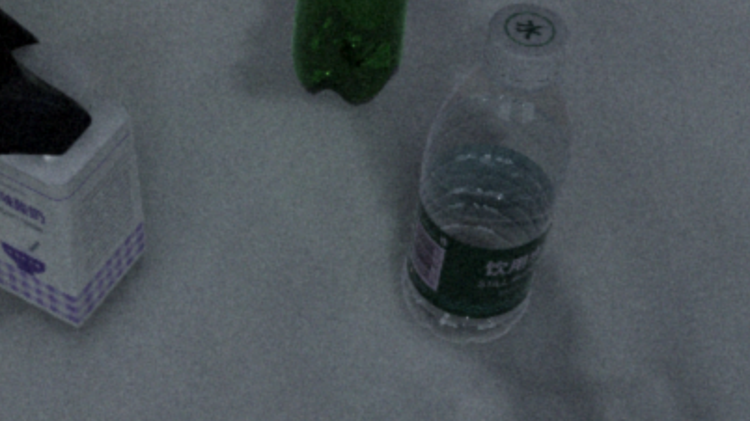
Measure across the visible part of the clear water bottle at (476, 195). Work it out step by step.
True size: about 5.8 cm
Edges: (420, 183), (555, 213)
Size in the image = sqrt((555 - 420)^2 + (213 - 183)^2) = 138 px
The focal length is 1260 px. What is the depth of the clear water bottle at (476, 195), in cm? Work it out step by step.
Distance from the camera = focal length * true size / size in the image = 1260 * 5.8 / 138 = 53.0 cm
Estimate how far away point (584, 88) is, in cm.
70.3
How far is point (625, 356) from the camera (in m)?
0.592
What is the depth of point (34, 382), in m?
0.573
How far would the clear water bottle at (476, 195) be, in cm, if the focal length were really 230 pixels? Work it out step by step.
Distance from the camera = focal length * true size / size in the image = 230 * 5.8 / 138 = 9.7 cm
